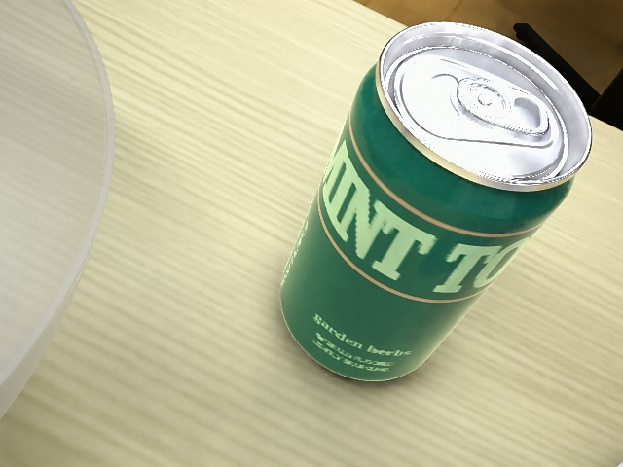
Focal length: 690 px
Input: From where this photo was taken, how far away is the green soda can @ [391, 209]?
Output: approx. 16.1cm
Input: From where this photo was taken, how far away is the point at [235, 419]?
Output: approx. 21.2cm
Input: From where this photo was taken, how far away is the point at [583, 455]?
Output: approx. 23.5cm
Input: From where this photo was taken, how far away is the point at [424, 72]?
Output: approx. 16.8cm
Input: From where this photo was taken, how far away is the point at [310, 180]?
Output: approx. 27.7cm
Input: From where this photo was taken, how far away is the point at [40, 464]?
Output: approx. 19.0cm
